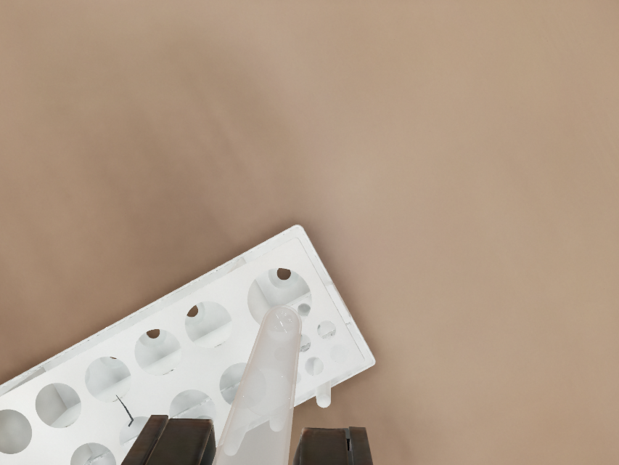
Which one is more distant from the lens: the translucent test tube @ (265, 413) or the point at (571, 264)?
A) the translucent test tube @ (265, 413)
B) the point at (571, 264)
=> B) the point at (571, 264)
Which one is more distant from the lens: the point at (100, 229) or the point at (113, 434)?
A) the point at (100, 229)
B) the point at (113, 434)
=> A) the point at (100, 229)
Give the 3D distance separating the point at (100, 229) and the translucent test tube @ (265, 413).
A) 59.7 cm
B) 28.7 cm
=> B) 28.7 cm
